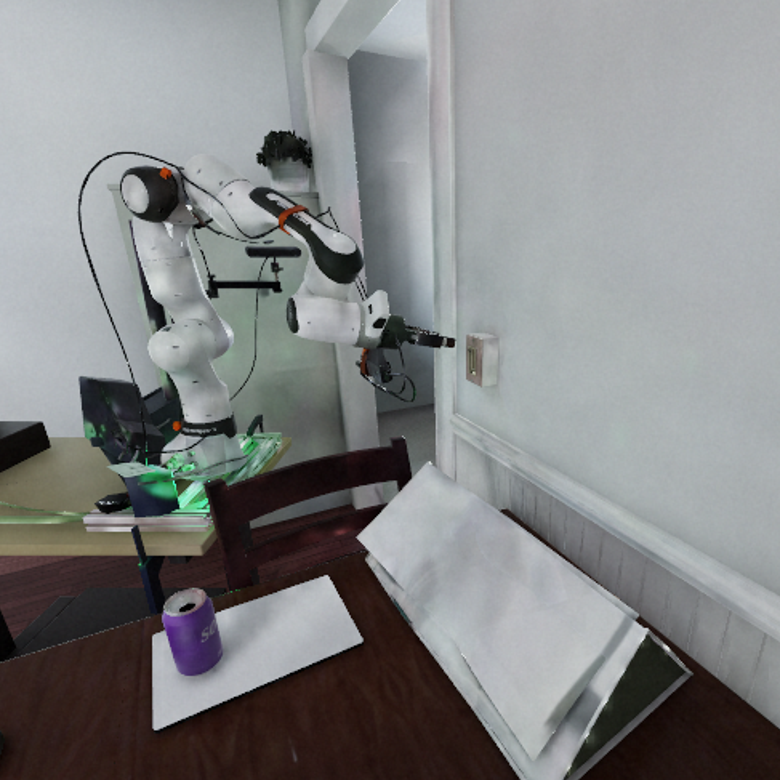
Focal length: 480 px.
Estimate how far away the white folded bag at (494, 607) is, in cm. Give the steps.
Actual span ≈ 55.7 cm
Opposite edges: (394, 499), (618, 742)
Span in the image = √((618 - 394)² + (742 - 499)²) = 330 px
Depth = focal length × actual span / span in the image = 480 × 55.7 / 330 = 81.0 cm
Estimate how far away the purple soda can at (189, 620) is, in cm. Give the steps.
Actual span ≈ 12.8 cm
Opposite edges: (182, 591), (202, 674)
Span in the image = √((202 - 182)² + (674 - 591)²) = 85 px
Depth = focal length × actual span / span in the image = 480 × 12.8 / 85 = 72.3 cm
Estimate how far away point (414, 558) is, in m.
0.90
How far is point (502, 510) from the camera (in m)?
1.19
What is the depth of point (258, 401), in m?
2.29
